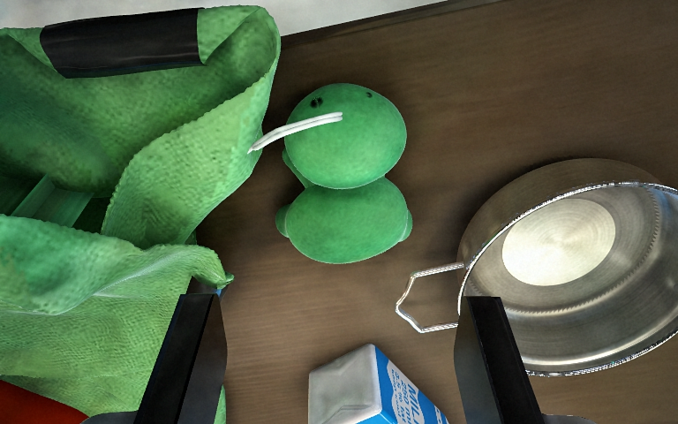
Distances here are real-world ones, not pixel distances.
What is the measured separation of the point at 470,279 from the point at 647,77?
10.5 cm

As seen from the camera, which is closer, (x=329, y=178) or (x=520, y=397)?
(x=520, y=397)

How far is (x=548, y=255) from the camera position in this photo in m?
0.23

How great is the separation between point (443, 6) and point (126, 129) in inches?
4.49

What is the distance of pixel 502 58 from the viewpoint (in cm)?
17.9

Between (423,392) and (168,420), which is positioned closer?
(168,420)

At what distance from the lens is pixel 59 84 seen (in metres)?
0.17

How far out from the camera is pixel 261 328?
9.89 inches

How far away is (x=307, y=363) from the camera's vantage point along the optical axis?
0.875 ft

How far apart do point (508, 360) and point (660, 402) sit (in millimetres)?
262

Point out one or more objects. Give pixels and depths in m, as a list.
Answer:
- green toy (367,141): 0.163 m

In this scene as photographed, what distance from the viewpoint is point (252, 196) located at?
208 millimetres

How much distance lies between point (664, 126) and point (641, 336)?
90 millimetres

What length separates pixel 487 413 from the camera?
91 mm

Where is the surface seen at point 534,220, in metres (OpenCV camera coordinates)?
(0.081, 0.003, 0.218)

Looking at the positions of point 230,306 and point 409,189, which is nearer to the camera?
point 409,189

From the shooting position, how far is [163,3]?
33.03 inches

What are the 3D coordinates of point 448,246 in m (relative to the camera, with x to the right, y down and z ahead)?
(0.047, 0.015, 0.225)
